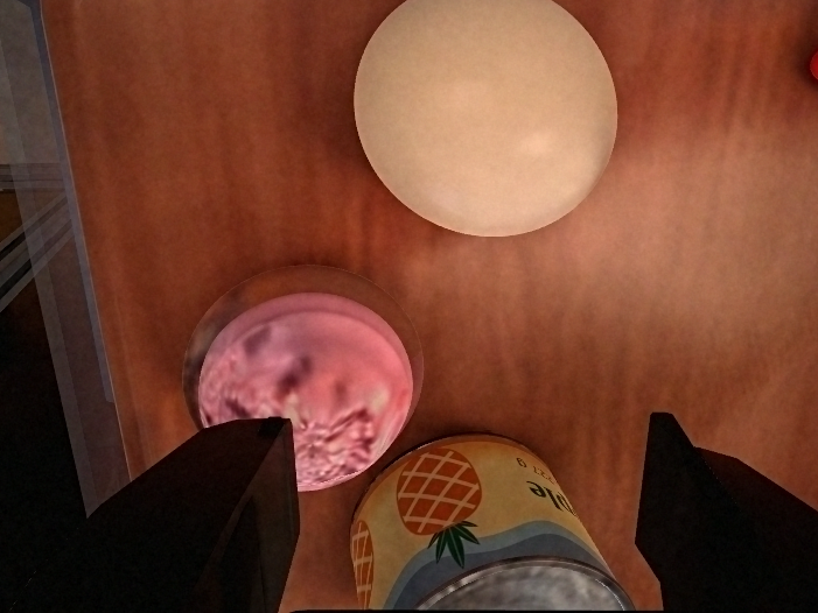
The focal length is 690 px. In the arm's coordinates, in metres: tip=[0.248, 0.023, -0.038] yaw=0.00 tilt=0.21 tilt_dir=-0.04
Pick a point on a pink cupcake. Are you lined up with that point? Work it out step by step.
Pink cupcake: pixel (317, 365)
Spot straight below the gripper: (409, 335)
Error right in the image ≈ -0.020 m
Error up in the image ≈ 0.003 m
Image right, in the arm's axes = (cos(yaw), sin(yaw)) = (cos(0.00), sin(0.00)) = (1.000, 0.000)
Image up, in the arm's axes = (-sin(yaw), cos(yaw)) = (0.000, 1.000)
Move = error right * image right + error up * image up = -0.020 * (1.000, 0.000) + 0.003 * (0.000, 1.000) = (-0.020, 0.003) m
Target = tip + move = (0.248, 0.023) + (-0.020, 0.003) = (0.228, 0.026) m
Length of the move = sqrt((-0.020)^2 + 0.003^2) = 0.02022 m
Lined up (within 0.02 m)? 0.02022 >= 0.02, so no
